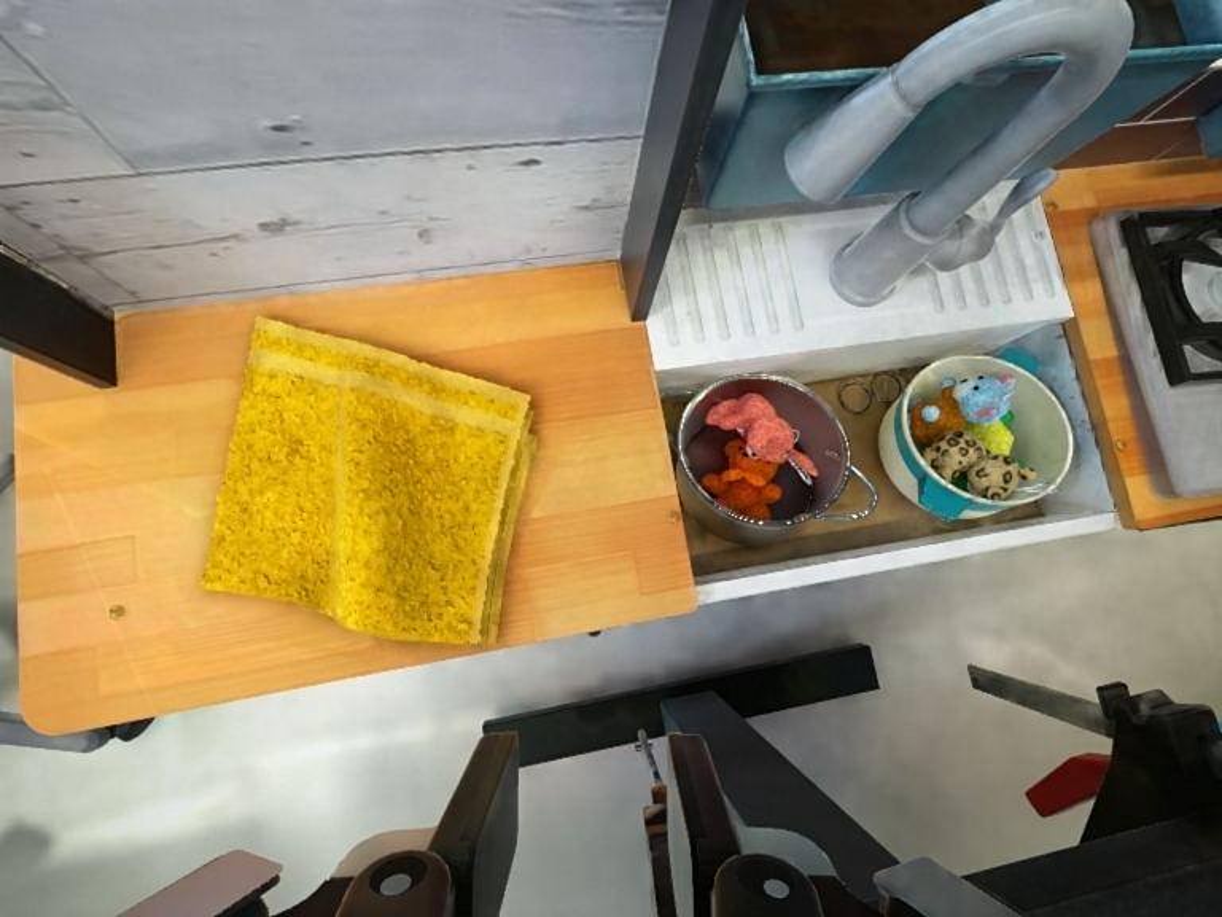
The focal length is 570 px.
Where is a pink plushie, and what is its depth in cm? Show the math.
Position in the image: (758, 424)
Endpoints: (750, 458), (782, 419)
Size in the image = sqrt((782 - 750)^2 + (458 - 419)^2) = 50 px
Actual size ≈ 3.7 cm
Depth = focal length * actual size / size in the image = 570 * 3.7 / 50 = 42.2 cm
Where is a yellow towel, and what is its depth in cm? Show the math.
Position in the image: (382, 444)
Endpoints: (227, 457), (516, 518)
Size in the image = sqrt((516 - 227)^2 + (518 - 457)^2) = 295 px
Actual size ≈ 17.7 cm
Depth = focal length * actual size / size in the image = 570 * 17.7 / 295 = 34.2 cm
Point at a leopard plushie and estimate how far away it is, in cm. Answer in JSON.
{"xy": [992, 472], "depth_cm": 41.5}
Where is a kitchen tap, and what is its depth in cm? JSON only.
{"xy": [1092, 23], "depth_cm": 20.2}
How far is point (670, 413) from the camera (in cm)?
49.7
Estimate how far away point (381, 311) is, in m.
0.381
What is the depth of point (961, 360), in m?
0.460
